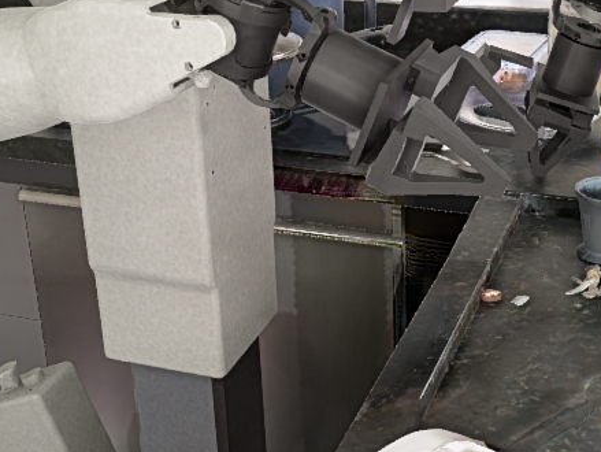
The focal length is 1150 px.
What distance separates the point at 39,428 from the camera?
59.44 inches

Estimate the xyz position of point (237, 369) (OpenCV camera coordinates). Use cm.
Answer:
(-7.5, 17.1, 138.7)

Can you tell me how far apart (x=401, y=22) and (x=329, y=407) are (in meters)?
1.030

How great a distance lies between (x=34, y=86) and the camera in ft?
2.825

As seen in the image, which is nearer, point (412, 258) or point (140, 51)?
point (140, 51)

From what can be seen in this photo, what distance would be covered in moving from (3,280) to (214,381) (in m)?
0.622

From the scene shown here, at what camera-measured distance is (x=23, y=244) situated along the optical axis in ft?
5.877

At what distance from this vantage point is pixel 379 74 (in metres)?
0.763

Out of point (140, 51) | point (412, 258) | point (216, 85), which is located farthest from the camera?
point (412, 258)

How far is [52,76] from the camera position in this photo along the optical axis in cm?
84.7

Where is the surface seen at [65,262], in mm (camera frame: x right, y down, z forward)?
(-359, 55, 1775)

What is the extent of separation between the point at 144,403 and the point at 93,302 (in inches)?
16.52

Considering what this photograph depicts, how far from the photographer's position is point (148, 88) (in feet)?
2.657

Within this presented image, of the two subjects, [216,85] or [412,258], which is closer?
[216,85]

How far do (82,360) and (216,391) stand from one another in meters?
0.552

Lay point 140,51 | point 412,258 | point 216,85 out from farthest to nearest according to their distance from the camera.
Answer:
point 412,258
point 216,85
point 140,51

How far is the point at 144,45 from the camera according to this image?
2.615 feet

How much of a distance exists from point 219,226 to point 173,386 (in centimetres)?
23.4

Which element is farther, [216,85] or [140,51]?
[216,85]

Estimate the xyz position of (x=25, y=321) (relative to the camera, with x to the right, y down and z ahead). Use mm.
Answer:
(-438, 151, 1858)

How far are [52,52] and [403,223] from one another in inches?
30.57

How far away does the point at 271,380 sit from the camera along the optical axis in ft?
5.640

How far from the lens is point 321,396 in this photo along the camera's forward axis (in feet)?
5.568
